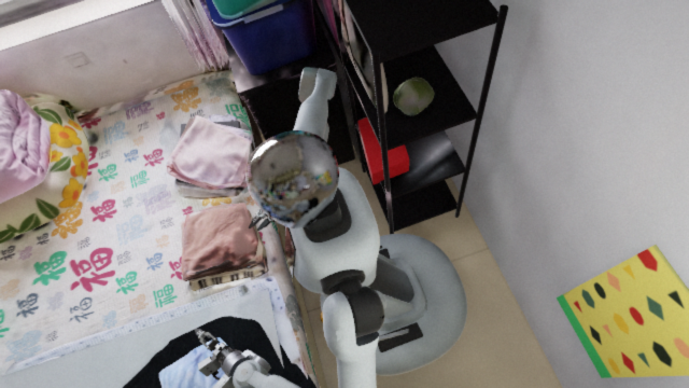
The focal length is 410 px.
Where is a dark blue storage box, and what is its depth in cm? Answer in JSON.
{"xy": [263, 36], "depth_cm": 153.5}
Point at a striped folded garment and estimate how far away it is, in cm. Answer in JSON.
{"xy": [242, 275], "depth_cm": 164.9}
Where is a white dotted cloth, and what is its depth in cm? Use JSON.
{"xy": [292, 345], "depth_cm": 149.0}
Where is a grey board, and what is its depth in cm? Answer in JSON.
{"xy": [130, 359], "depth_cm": 155.1}
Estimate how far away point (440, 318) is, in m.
1.631
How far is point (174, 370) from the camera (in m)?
1.455
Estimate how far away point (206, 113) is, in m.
2.091
